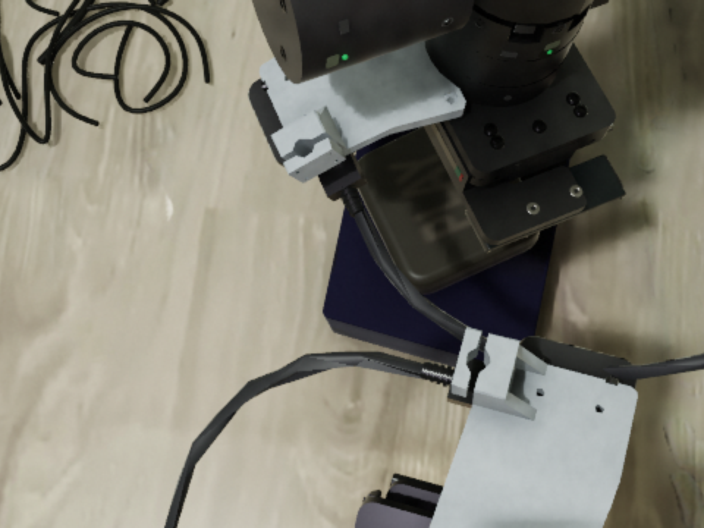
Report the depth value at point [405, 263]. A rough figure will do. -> 20 in
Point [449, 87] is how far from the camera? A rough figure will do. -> 15 in
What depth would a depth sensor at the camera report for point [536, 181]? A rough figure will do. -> 15 in
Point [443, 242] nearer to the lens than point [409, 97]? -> No
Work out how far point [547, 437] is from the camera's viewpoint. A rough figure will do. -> 12 in
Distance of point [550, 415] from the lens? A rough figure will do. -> 12 in
